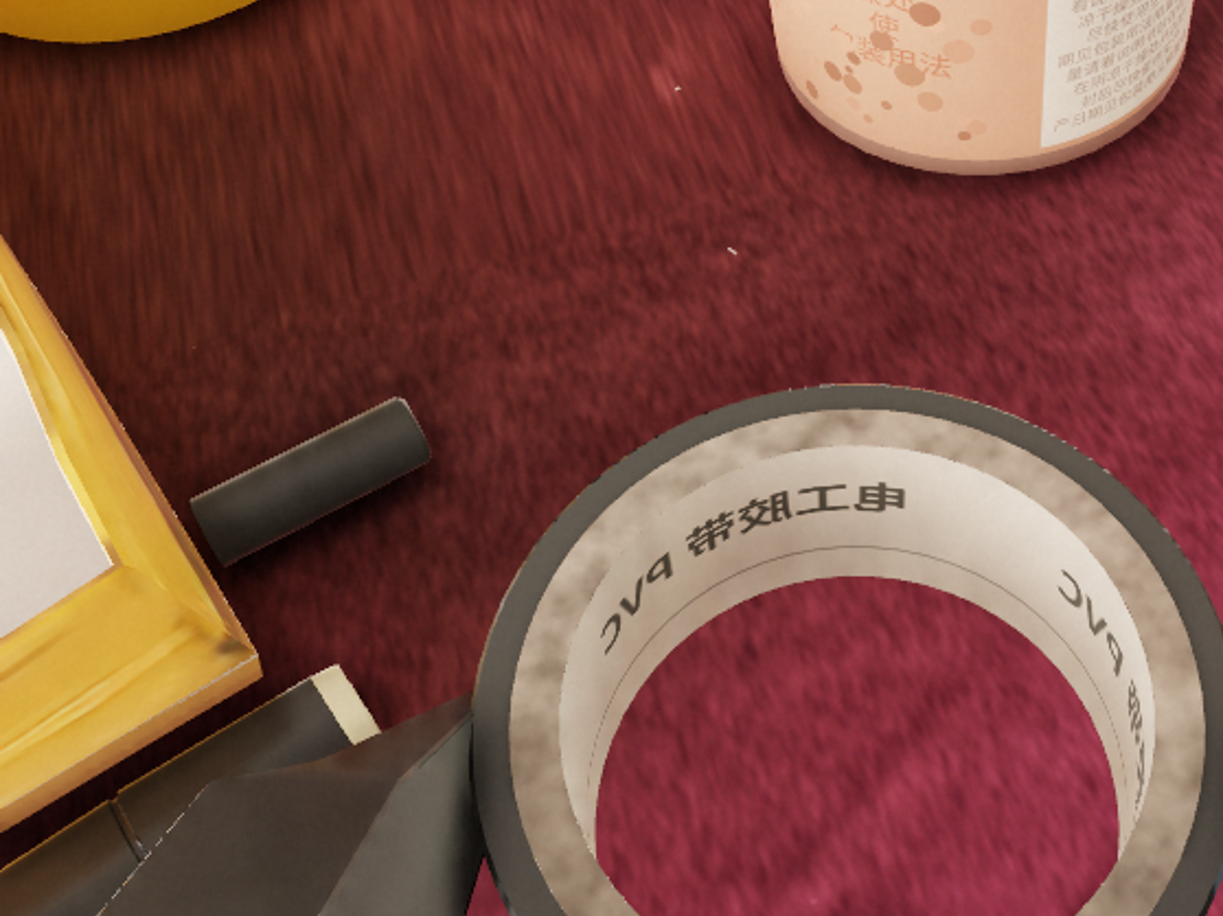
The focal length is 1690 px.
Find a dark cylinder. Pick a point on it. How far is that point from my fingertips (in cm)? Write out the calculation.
Where the fingertips would meet: at (856, 707), depth ~ 14.1 cm
Dark cylinder: at (259, 491), depth ~ 26.5 cm
Ahead = object depth - fingertip depth = 26.5 - 14.1 = 12.4 cm
Right of the fingertips ~ -9.2 cm
Down from the fingertips ~ -0.2 cm
Total distance = sqrt(ahead**2 + right**2 + down**2) = sqrt(12.4**2 + (-9.2)**2 + (-0.2)**2) = 15.4 cm
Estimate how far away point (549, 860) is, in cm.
11.8
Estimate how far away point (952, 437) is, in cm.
14.0
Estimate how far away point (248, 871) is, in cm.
9.3
